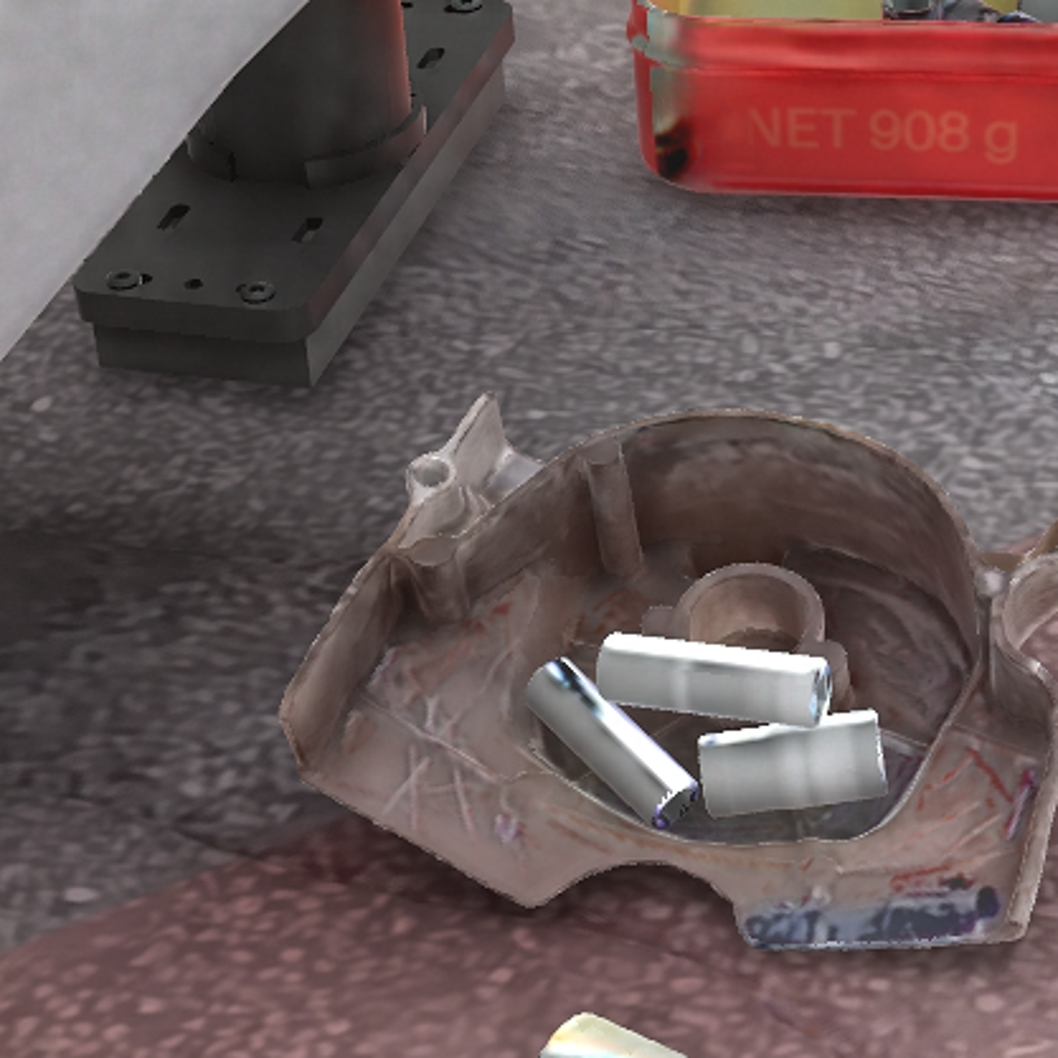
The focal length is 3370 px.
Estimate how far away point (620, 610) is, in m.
0.798
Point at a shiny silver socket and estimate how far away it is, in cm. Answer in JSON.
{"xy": [719, 683], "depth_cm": 74.2}
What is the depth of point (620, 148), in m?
1.040
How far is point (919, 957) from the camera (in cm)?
72.3
